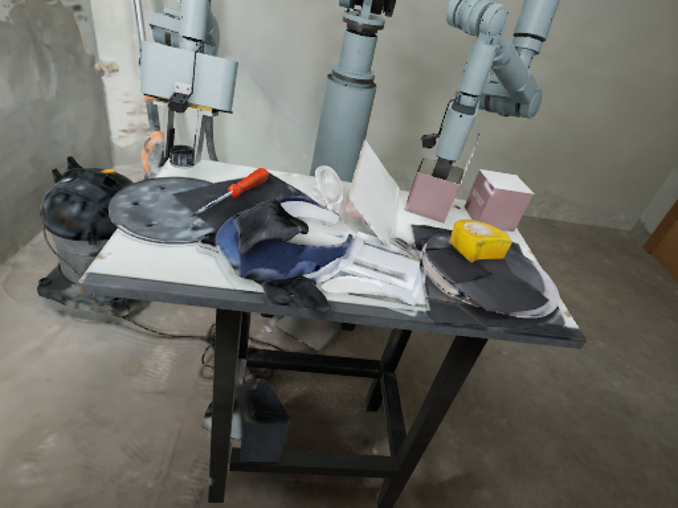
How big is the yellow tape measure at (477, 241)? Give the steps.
Real span ≈ 10.1 cm
Opposite edges: (451, 235), (508, 249)
Apparent span = √((508 − 451)² + (249 − 235)²) = 59 px
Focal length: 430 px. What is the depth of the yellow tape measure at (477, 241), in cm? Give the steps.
Distance = focal length × real span / apparent span = 430 × 10.1 / 59 = 73.6 cm
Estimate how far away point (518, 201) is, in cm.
86.6
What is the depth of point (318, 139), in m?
1.434
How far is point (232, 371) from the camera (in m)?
0.785
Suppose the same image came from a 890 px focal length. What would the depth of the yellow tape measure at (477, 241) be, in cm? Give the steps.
Distance = focal length × real span / apparent span = 890 × 10.1 / 59 = 152.4 cm
